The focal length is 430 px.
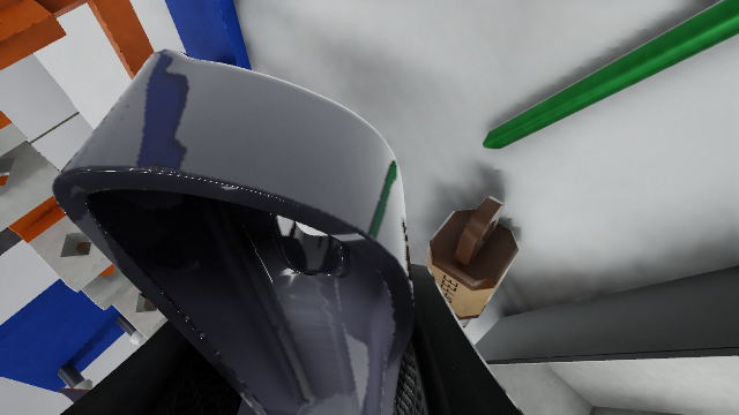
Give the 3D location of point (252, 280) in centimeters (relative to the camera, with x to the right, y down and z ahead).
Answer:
(-1.9, 1.2, 7.2)

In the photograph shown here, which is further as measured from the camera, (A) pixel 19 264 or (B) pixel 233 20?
(A) pixel 19 264

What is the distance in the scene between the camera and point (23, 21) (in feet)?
0.57

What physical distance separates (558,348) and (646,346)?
0.170ft

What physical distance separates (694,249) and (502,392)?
157 millimetres

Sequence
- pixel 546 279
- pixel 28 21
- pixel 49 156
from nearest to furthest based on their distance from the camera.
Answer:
pixel 28 21 < pixel 546 279 < pixel 49 156

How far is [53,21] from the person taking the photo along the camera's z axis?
177mm

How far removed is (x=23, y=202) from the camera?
0.13 meters

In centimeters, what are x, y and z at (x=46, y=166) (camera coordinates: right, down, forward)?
(-9.7, -1.2, 13.0)

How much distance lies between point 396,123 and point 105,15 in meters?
0.15

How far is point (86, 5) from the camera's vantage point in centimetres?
41.9

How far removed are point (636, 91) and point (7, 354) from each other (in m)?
0.34

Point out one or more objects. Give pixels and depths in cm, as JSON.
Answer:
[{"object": "rod", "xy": [626, 75], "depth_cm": 12.8}, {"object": "dark shallow tray", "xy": [192, 203], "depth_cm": 5.2}, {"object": "container", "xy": [473, 265], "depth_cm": 21.8}]

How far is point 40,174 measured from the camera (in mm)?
129

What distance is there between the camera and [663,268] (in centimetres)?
18.3

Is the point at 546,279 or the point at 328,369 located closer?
the point at 328,369

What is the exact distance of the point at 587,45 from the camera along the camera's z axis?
141 millimetres

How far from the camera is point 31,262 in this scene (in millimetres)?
988
